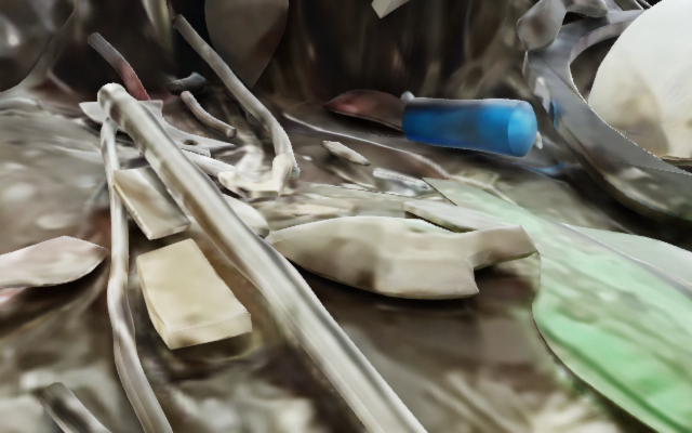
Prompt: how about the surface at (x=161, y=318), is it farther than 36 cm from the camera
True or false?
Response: false

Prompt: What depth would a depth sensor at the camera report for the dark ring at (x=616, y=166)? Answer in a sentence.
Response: It's 27.5 cm away.

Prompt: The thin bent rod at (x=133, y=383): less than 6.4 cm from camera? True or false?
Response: false

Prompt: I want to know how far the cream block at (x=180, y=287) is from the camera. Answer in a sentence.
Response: It's 17.5 cm away.

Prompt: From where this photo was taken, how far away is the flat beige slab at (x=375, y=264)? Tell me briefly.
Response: About 17.7 cm from the camera.

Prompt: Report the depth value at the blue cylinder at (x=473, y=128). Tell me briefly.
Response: Looks like 30.6 cm.

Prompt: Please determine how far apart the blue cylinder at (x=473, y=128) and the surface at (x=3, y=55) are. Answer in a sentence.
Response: It comes to 18.9 cm.

